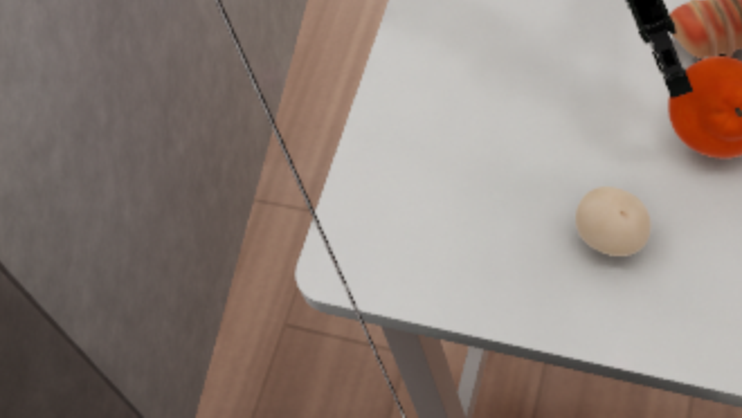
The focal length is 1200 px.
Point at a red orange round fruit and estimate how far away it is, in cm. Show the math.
Location: (720, 129)
Opposite edges: (720, 56), (720, 156)
Span in pixels = 156 − 56 = 100 px
True span ≈ 8.6 cm
Depth = focal length × true span ÷ span in pixels = 1200 × 8.6 ÷ 100 = 103.2 cm
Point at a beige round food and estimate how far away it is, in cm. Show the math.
Location: (623, 214)
Opposite edges: (580, 204), (647, 238)
Span in pixels = √((647 − 580)² + (238 − 204)²) = 75 px
True span ≈ 6.0 cm
Depth = focal length × true span ÷ span in pixels = 1200 × 6.0 ÷ 75 = 96.0 cm
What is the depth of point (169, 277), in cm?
172.4
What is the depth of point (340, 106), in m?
2.110
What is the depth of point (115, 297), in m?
1.563
